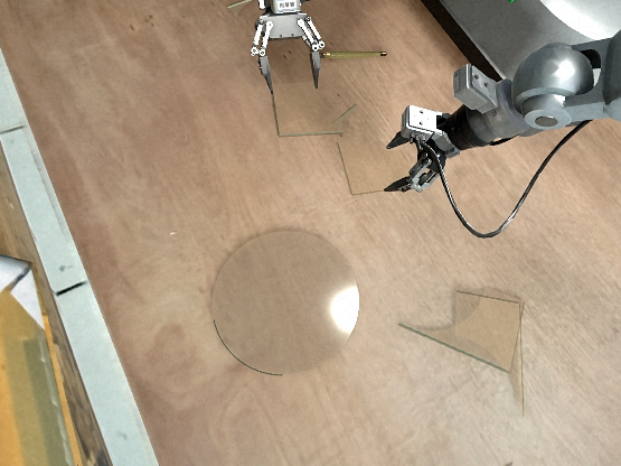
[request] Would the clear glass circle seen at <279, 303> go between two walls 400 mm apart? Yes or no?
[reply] Yes.
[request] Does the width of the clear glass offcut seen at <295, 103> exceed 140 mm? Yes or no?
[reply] No.
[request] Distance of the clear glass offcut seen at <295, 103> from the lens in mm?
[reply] 743 mm.
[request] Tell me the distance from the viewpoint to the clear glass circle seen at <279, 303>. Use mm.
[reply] 676 mm.
